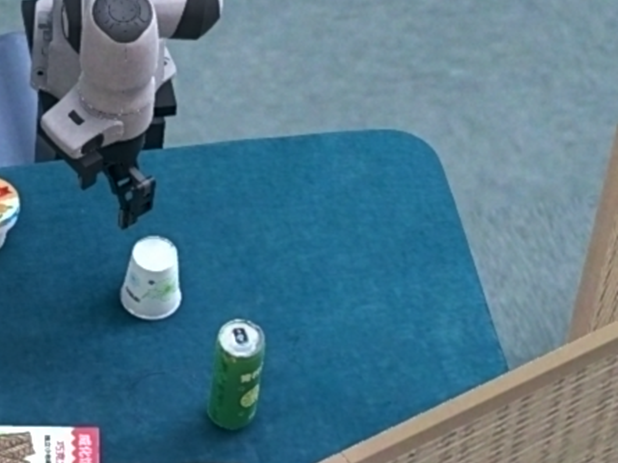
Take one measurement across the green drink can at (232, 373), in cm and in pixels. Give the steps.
Actual size ≈ 5.6 cm
Edge pixels: (213, 371), (260, 377)
Apparent size = sqrt((260 - 213)^2 + (377 - 371)^2) = 47 px
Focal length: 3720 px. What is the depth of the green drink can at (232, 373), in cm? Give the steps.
Distance from the camera = focal length * actual size / apparent size = 3720 * 5.6 / 47 = 443.2 cm
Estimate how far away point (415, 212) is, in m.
4.646
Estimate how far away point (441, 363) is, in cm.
449.2
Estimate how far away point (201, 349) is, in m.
4.489
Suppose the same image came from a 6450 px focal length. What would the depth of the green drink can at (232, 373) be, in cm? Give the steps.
Distance from the camera = focal length * actual size / apparent size = 6450 * 5.6 / 47 = 768.5 cm
